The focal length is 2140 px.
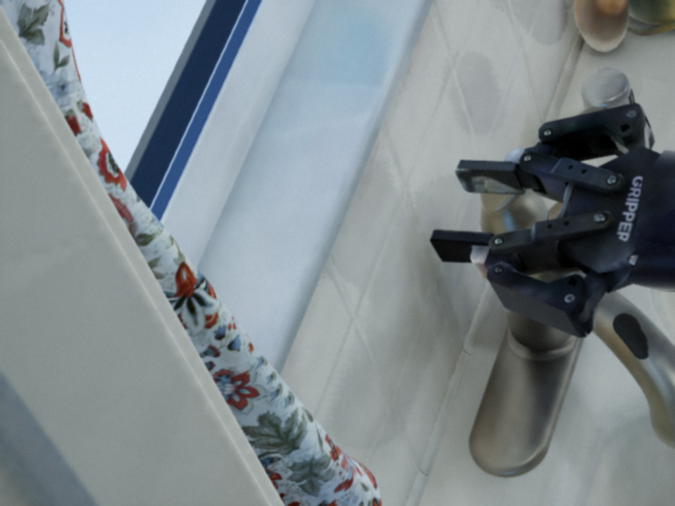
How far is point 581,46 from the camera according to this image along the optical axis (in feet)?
6.081

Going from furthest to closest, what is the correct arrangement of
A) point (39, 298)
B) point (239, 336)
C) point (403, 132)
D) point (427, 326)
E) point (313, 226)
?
point (427, 326) > point (403, 132) > point (313, 226) > point (239, 336) > point (39, 298)

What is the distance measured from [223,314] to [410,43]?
404 millimetres

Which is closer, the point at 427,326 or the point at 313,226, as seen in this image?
the point at 313,226

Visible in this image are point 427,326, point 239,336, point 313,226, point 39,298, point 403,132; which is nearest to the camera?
point 39,298

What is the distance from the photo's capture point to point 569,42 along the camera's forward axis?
6.030 ft

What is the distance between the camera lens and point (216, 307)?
3.507ft

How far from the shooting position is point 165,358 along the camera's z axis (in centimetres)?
50.9

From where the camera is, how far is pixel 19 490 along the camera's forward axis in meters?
0.469

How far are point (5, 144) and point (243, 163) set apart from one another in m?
0.965

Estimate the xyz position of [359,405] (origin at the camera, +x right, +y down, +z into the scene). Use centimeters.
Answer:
(1.6, 10.8, 150.8)

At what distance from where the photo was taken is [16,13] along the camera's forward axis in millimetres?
937

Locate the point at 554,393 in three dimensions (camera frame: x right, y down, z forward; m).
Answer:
(0.167, 0.109, 1.652)

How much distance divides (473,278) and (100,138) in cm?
75.0

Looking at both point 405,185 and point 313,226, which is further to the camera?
point 405,185

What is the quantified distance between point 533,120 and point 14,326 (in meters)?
1.361

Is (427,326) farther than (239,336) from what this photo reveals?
Yes

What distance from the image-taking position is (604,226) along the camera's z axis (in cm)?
111.8

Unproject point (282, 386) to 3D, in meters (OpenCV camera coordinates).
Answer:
(-0.029, 0.071, 1.137)

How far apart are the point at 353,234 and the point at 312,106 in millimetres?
99

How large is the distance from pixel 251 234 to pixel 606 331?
0.263 meters

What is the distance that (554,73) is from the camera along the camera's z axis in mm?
1809

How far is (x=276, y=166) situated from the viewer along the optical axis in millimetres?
1384
